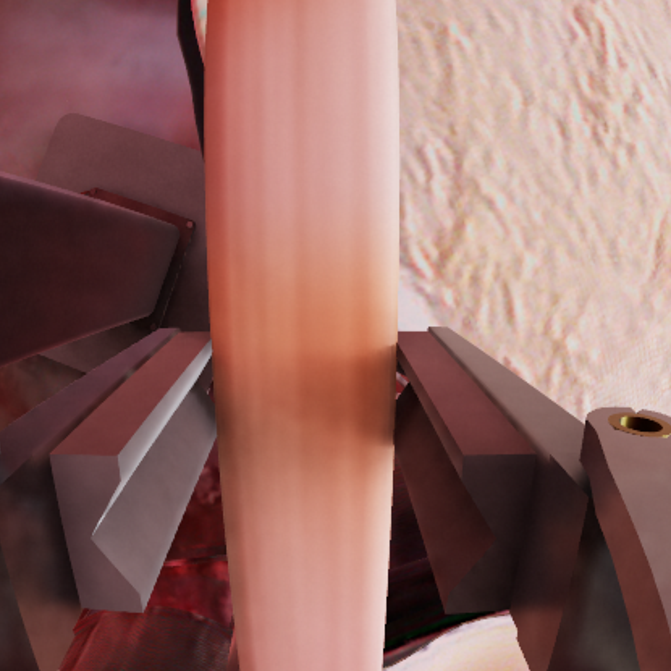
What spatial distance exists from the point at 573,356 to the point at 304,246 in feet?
0.46

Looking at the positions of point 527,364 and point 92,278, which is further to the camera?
point 92,278

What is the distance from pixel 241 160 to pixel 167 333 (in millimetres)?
35

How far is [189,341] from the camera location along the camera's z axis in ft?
0.34

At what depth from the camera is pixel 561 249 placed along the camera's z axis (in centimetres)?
20.0

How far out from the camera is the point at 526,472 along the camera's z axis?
56 mm

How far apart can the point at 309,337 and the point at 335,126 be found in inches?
1.43

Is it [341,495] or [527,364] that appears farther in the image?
[527,364]

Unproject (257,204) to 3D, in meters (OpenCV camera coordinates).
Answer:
(-0.013, -0.022, 0.099)

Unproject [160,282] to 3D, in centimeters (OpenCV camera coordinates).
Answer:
(-28.0, -8.9, 92.7)

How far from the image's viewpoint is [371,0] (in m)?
0.09

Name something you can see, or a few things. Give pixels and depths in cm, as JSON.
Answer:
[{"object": "long wooden stick", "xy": [337, 41], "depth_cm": 9.3}]

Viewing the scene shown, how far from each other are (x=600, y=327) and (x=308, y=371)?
0.470 feet

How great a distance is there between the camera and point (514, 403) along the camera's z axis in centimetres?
6.8

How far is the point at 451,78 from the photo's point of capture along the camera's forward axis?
19.1 centimetres

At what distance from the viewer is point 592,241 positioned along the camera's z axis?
199 mm

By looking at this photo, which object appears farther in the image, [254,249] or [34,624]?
[254,249]

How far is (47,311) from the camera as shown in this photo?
1.649ft
